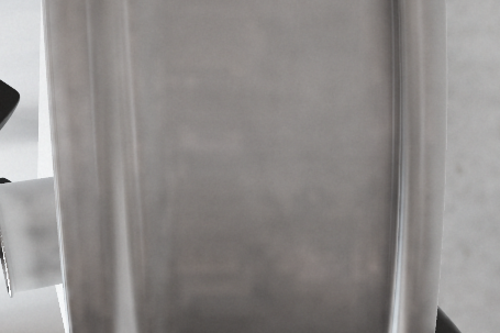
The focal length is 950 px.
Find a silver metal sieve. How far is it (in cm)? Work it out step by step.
Pixel: (262, 268)
Endpoints: (58, 230), (443, 230)
Size in pixels = 443 - 58 = 385 px
True size ≈ 4.8 cm
Distance from the camera = focal length * true size / size in pixels = 950 * 4.8 / 385 = 11.8 cm
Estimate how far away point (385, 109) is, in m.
0.116
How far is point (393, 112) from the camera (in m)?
0.116
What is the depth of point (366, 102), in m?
0.116
